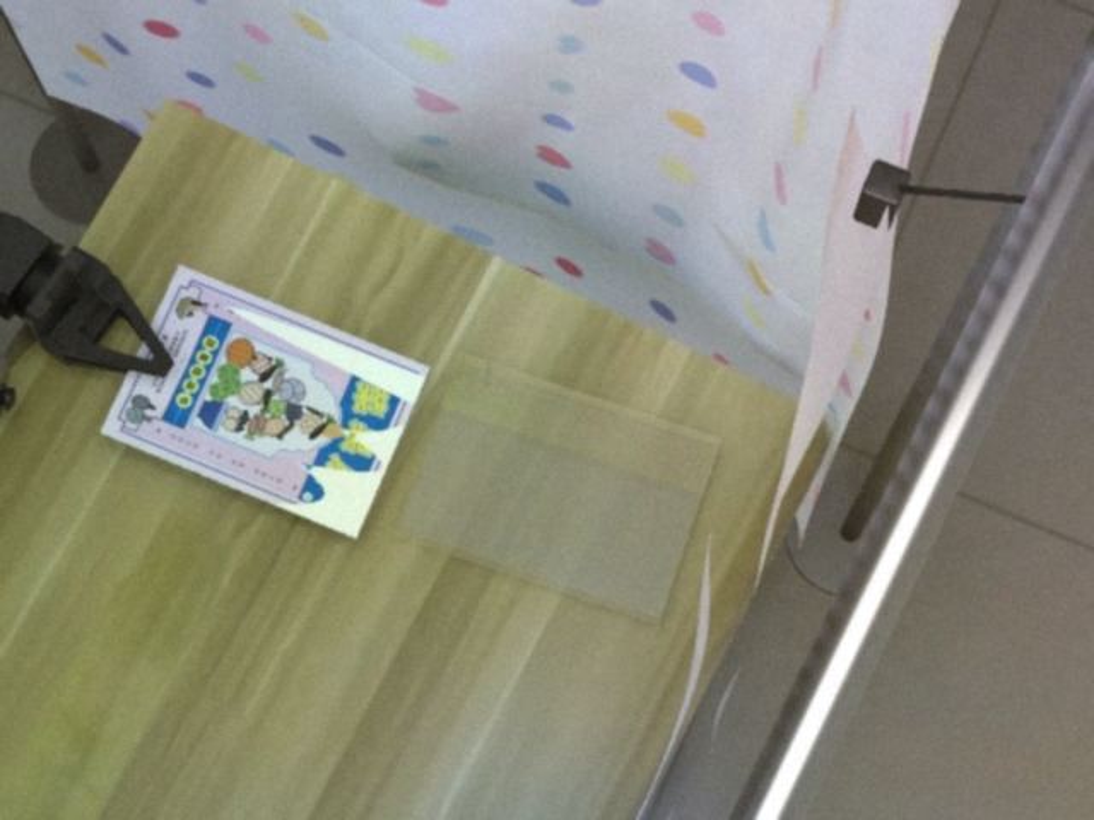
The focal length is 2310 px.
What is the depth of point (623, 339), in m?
1.809
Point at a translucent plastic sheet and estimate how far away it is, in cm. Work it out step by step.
Position in the image: (542, 467)
Edge pixels: (427, 443), (690, 532)
Size in pixels = sqrt((690 - 427)**2 + (532 - 443)**2) = 278 px
Real size ~ 21.2 cm
Distance = focal length * real size / size in pixels = 2310 * 21.2 / 278 = 176.2 cm
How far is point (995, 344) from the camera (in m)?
0.726
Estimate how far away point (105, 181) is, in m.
2.630
